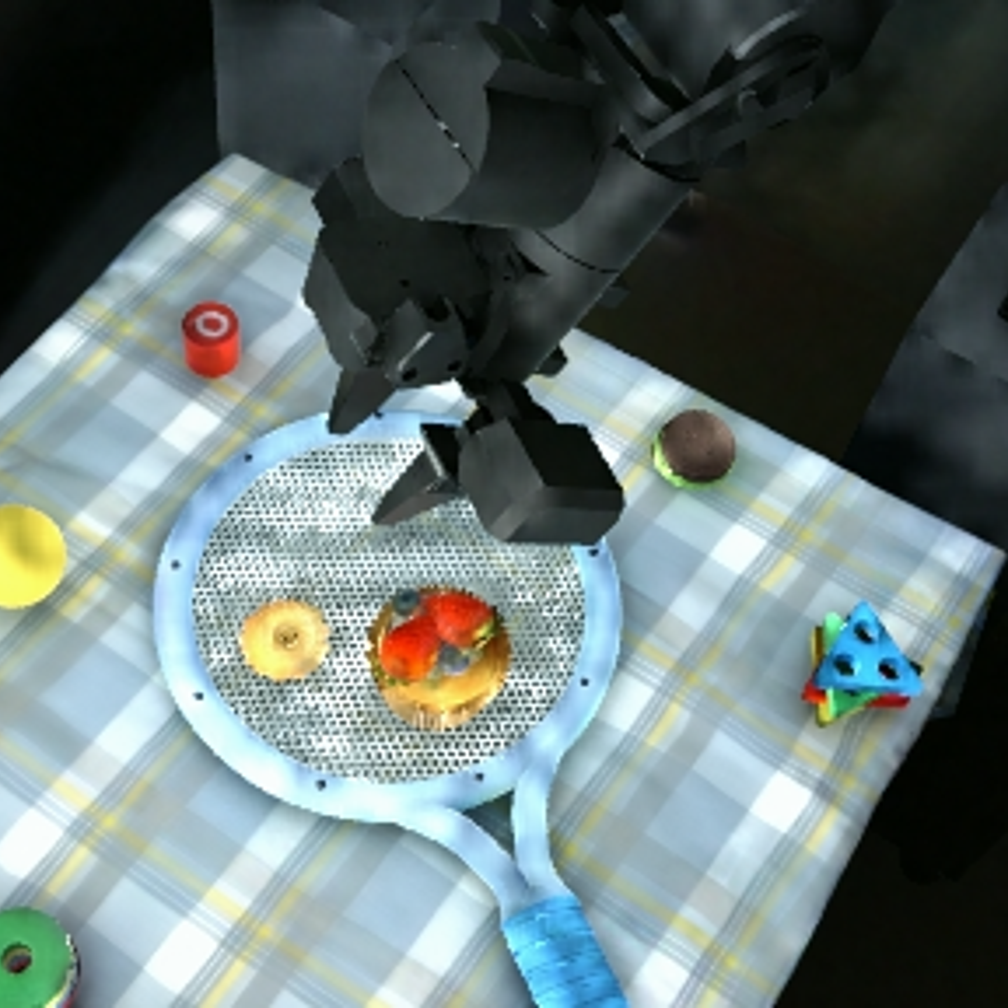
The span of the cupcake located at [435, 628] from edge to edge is 6.7 centimeters.
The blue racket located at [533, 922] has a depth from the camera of 76.6 centimeters.
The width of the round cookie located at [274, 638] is 4.2 centimeters.
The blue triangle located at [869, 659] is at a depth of 83.8 centimeters.
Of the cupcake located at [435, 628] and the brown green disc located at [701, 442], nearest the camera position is the cupcake.
